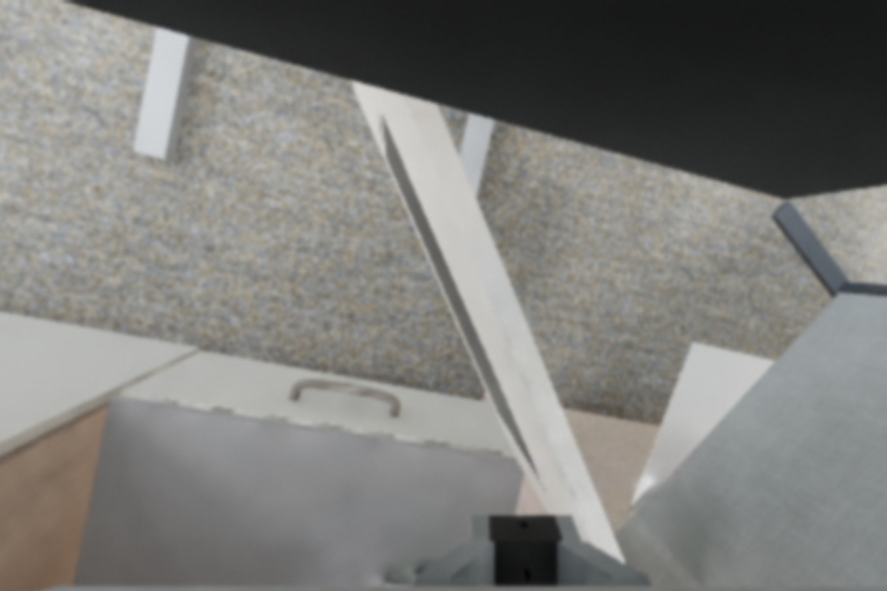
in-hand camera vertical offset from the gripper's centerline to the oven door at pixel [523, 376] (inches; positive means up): +1.8
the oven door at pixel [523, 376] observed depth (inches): 5.9
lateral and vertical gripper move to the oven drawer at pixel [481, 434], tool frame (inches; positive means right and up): (-0.7, -2.3)
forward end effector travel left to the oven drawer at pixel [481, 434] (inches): 11.4
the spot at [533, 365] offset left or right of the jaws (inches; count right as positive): +0.2
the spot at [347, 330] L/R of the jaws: left
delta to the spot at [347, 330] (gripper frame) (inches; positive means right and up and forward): (-7.0, +1.0, +16.2)
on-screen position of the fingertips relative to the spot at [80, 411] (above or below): below
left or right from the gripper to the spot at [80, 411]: left
